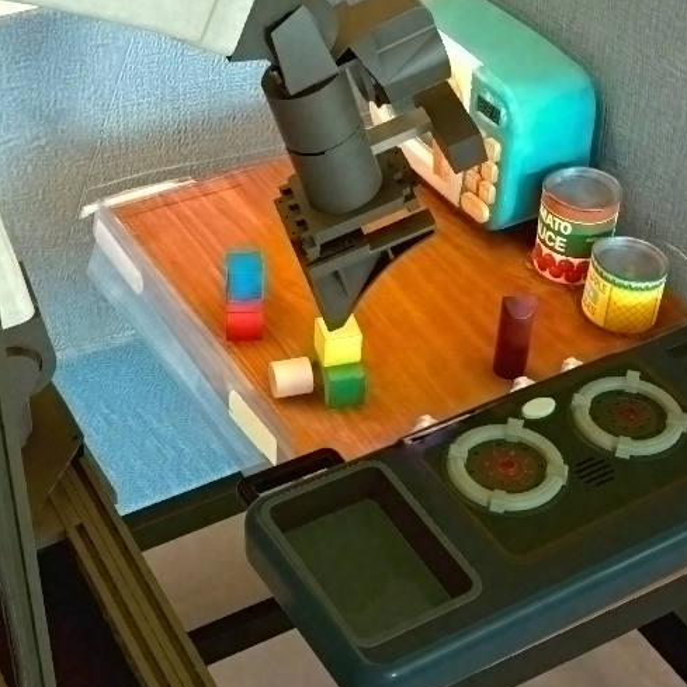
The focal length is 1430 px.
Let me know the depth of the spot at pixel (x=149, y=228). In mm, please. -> 1303
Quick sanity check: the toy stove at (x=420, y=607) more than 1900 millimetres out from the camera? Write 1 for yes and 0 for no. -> 0
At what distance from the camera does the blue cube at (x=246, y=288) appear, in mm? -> 1169
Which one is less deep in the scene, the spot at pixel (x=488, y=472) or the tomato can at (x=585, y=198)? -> spot at pixel (x=488, y=472)
